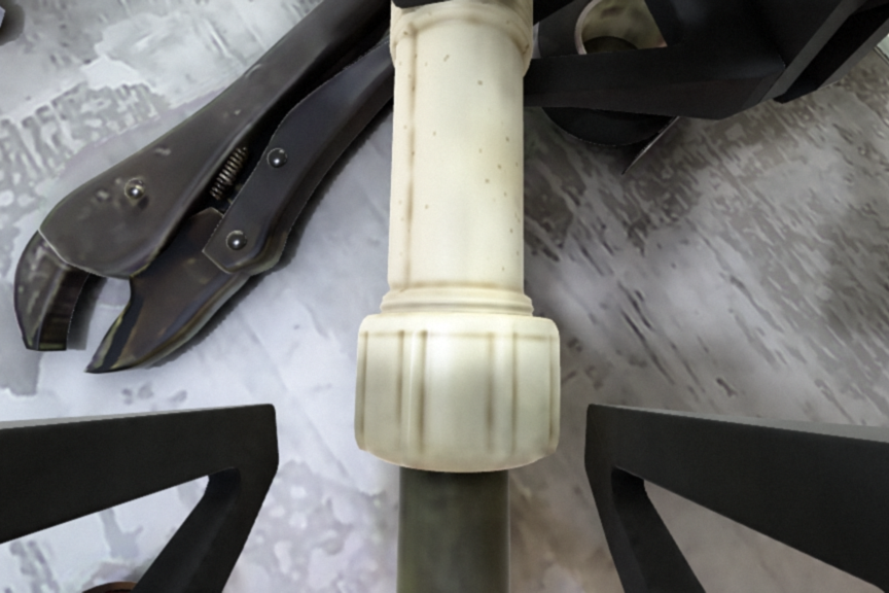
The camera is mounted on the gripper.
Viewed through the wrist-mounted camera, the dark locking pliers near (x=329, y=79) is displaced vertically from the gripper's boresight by 9.4 centimetres up.
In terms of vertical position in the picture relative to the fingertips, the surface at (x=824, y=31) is further up.
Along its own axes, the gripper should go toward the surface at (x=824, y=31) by 8.2 centimetres to the right and 8.3 centimetres up.
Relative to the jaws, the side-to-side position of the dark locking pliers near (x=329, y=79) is 3.9 centimetres to the left.
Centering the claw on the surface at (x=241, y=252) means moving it 6.6 centimetres to the left and 3.5 centimetres up.
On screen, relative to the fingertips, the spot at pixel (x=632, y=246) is higher.
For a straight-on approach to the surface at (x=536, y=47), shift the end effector 3.3 centimetres to the right and 10.5 centimetres up.
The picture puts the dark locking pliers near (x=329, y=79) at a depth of 14.3 centimetres.
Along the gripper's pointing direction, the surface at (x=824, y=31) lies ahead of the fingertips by 1.3 centimetres.
